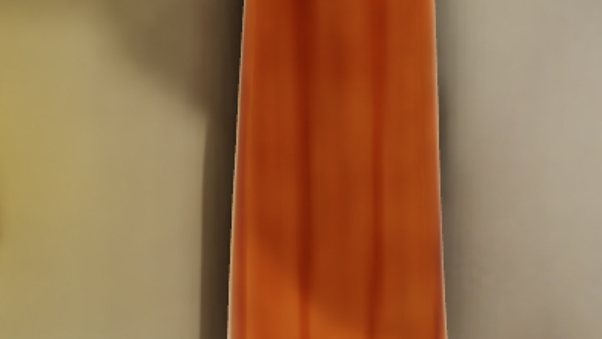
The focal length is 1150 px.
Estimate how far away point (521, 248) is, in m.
0.12
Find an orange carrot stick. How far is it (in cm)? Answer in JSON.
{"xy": [305, 83], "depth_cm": 10.2}
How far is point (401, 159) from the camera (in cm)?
10.5
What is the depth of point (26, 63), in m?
0.12
